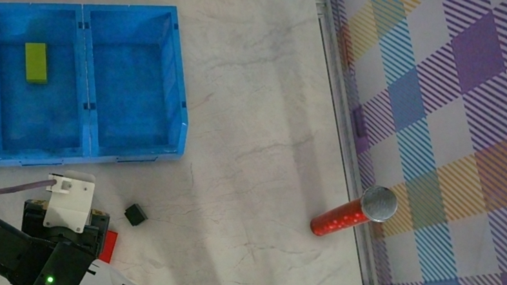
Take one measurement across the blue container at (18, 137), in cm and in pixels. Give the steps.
Physical size ≈ 25.0 cm
Opposite edges: (32, 2), (38, 165)
Size in pixels = √((38 − 32)² + (165 − 2)²) = 163 px
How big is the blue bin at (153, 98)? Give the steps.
Physical size ≈ 24.9 cm
Opposite edges: (132, 5), (140, 161)
Size in pixels = √((140 − 132)² + (161 − 5)²) = 156 px
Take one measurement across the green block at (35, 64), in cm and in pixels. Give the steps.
Physical size ≈ 6.6 cm
Opposite edges: (35, 43), (36, 81)
Size in pixels = √((36 − 35)² + (81 − 43)²) = 38 px
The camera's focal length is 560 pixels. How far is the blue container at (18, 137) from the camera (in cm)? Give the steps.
Distance = focal length × physical size ÷ size in pixels = 560 × 25.0 ÷ 163 = 85.9 cm
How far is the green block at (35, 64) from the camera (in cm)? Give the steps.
Distance = focal length × physical size ÷ size in pixels = 560 × 6.6 ÷ 38 = 97.3 cm
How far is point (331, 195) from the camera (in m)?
1.026
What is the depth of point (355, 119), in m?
1.128
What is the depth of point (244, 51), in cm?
104.8
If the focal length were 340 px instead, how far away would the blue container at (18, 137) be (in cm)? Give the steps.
Distance = focal length × physical size ÷ size in pixels = 340 × 25.0 ÷ 163 = 52.1 cm
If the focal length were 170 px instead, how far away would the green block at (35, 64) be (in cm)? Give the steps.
Distance = focal length × physical size ÷ size in pixels = 170 × 6.6 ÷ 38 = 29.5 cm
